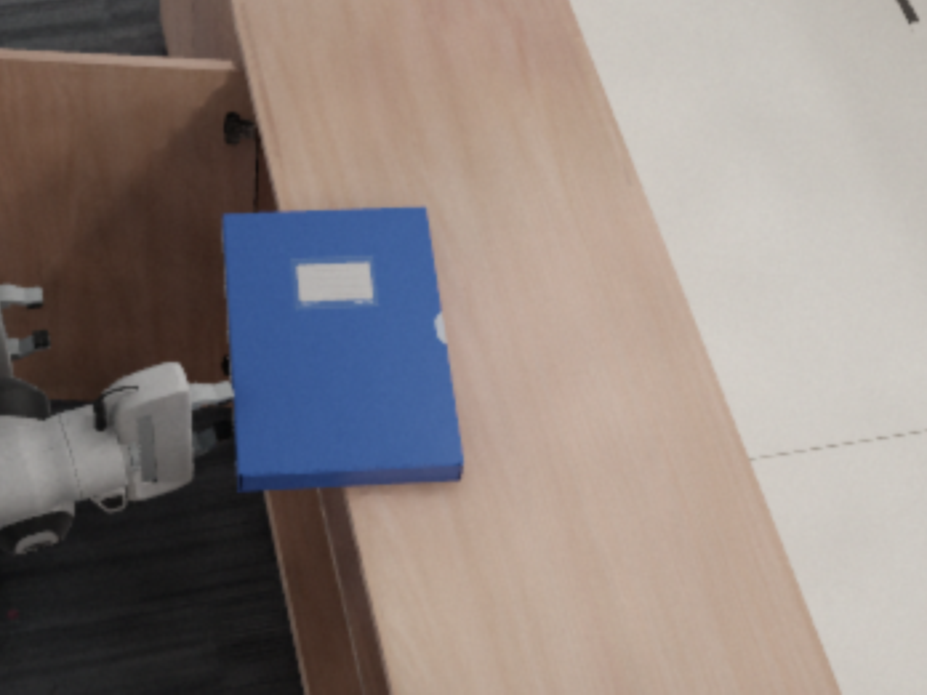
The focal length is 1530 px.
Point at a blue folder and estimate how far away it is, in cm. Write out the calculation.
Position in the image: (376, 406)
Endpoints: (229, 353), (447, 341)
Span in pixels = sqrt((447 - 229)^2 + (353 - 341)^2) = 218 px
True span: about 22.5 cm
Depth = focal length * true span / span in pixels = 1530 * 22.5 / 218 = 157.9 cm
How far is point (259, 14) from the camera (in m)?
1.873
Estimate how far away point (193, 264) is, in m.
2.202
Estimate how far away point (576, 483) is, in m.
1.548
